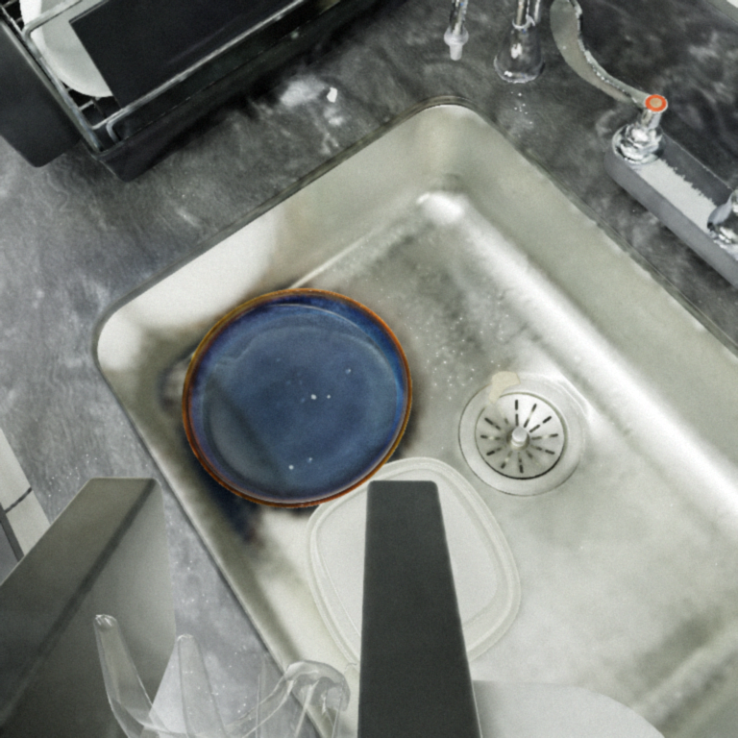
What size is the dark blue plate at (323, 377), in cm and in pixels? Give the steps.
Actual size ≈ 22.0 cm
Edges: (181, 397), (412, 397)
Size in pixels = 412 − 181 = 231 px
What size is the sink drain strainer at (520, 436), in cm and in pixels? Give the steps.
Actual size ≈ 8.2 cm
Edges: (475, 436), (564, 436)
Size in pixels = 564 − 475 = 89 px
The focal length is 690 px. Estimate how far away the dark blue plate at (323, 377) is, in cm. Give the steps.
Distance = focal length × actual size ÷ size in pixels = 690 × 22.0 ÷ 231 = 65.7 cm
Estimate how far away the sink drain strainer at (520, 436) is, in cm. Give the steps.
Distance = focal length × actual size ÷ size in pixels = 690 × 8.2 ÷ 89 = 63.6 cm
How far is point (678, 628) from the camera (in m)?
0.568
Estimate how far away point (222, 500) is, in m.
0.640
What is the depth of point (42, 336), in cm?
56.7
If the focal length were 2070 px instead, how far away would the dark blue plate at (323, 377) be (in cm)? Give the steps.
Distance = focal length × actual size ÷ size in pixels = 2070 × 22.0 ÷ 231 = 197.1 cm
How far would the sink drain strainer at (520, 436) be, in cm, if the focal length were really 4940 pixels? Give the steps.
Distance = focal length × actual size ÷ size in pixels = 4940 × 8.2 ÷ 89 = 455.1 cm
